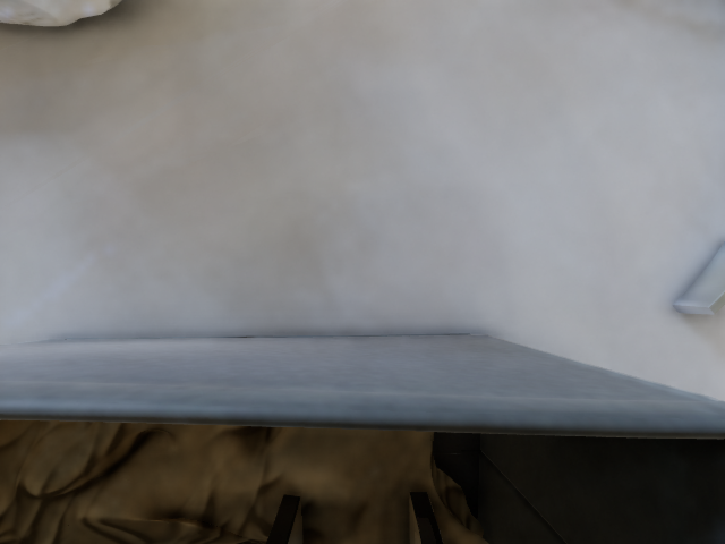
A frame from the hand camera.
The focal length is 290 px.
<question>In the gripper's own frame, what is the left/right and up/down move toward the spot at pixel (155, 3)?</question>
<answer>In gripper coordinates, pointing the fingers straight at the spot at pixel (155, 3) calls for a shift of 142 millimeters to the left and 294 millimeters up.</answer>
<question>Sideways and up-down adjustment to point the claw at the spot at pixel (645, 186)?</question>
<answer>Adjust 198 millimeters to the right and 166 millimeters up.</answer>
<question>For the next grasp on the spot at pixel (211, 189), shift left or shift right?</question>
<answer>Confirmed: left.</answer>
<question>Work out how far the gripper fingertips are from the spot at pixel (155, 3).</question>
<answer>Looks like 332 millimeters.</answer>
